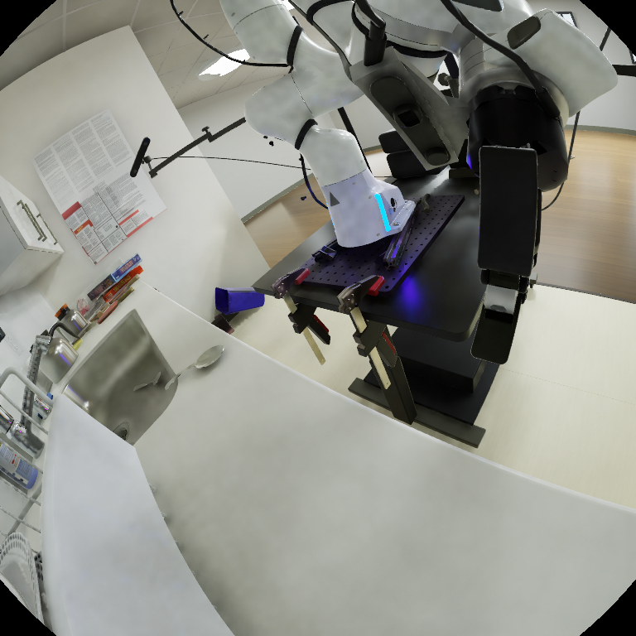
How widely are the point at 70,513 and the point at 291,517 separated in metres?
0.143

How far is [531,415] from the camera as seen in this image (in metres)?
0.799

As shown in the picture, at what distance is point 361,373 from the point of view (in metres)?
1.347

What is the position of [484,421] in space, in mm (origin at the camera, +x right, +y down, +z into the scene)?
(621, 389, 887)

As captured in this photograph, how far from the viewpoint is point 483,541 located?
0.104 meters

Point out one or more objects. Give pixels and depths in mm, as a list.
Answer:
- spoon (209, 357): 365 mm
- silver container (61, 348): 748 mm

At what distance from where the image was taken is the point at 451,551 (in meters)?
0.108

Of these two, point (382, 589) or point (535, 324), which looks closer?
point (382, 589)

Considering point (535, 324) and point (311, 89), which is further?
point (535, 324)

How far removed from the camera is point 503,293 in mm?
119

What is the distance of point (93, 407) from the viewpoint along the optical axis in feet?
2.514

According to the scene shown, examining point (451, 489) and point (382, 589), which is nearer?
point (382, 589)

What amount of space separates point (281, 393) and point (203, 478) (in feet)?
0.370

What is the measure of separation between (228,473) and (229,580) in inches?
3.81

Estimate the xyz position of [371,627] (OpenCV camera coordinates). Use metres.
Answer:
(0.030, 0.172, 0.087)

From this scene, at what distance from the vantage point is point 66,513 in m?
0.078

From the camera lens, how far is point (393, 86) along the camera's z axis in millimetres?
135

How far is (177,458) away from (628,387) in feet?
4.634
